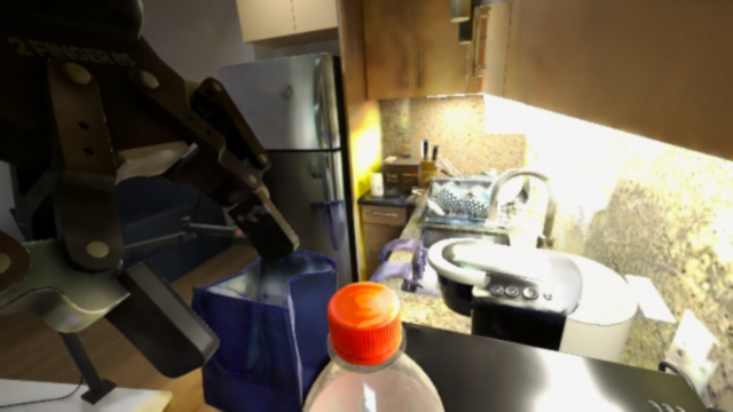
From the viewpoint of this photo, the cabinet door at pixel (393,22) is 1618 millimetres away.
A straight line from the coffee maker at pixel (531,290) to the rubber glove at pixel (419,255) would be 767 millimetres long.
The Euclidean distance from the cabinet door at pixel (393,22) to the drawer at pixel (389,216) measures 1119 millimetres.
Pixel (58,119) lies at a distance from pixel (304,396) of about 869 millimetres.
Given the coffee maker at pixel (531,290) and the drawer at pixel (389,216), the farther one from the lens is the drawer.
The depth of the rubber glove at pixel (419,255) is 1188 millimetres.
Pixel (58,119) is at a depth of 81 millimetres.
